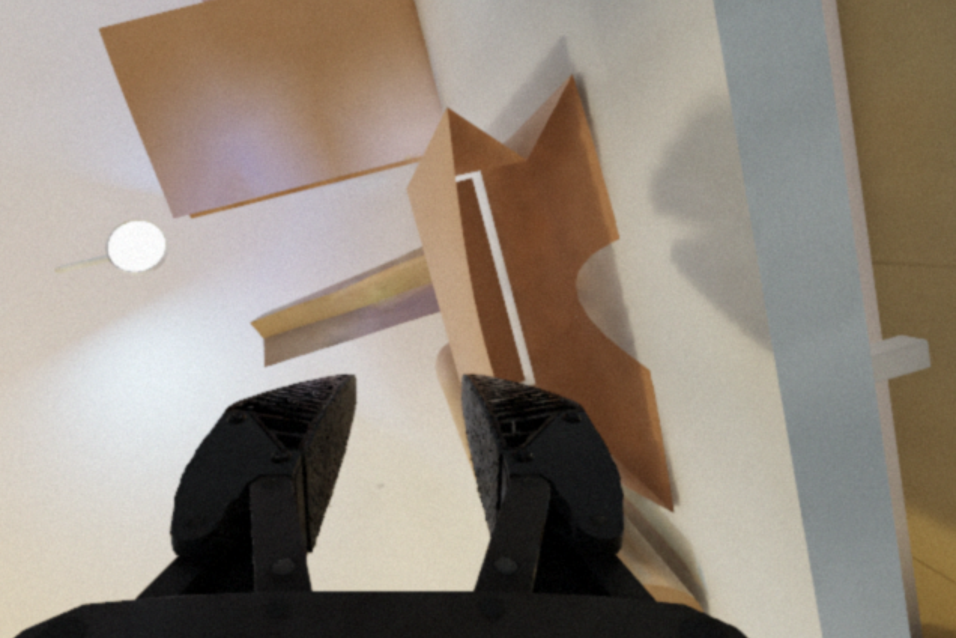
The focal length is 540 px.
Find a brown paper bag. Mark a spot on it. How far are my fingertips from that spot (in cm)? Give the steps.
Where the fingertips would meet: at (409, 385), depth ≈ 19.1 cm
Brown paper bag: at (370, 91), depth ≈ 59.8 cm
Forward = object depth - fingertip depth = 59.8 - 19.1 = 40.7 cm
Right of the fingertips ≈ -5.2 cm
Down from the fingertips ≈ -27.7 cm
Straight-line distance = sqrt(forward^2 + right^2 + down^2) = sqrt(40.7^2 + (-5.2)^2 + (-27.7)^2) = 49.5 cm
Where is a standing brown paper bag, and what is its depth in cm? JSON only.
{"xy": [558, 235], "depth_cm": 32.4}
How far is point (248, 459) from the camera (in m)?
0.116
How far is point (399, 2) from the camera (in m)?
0.585
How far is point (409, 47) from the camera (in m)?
0.593
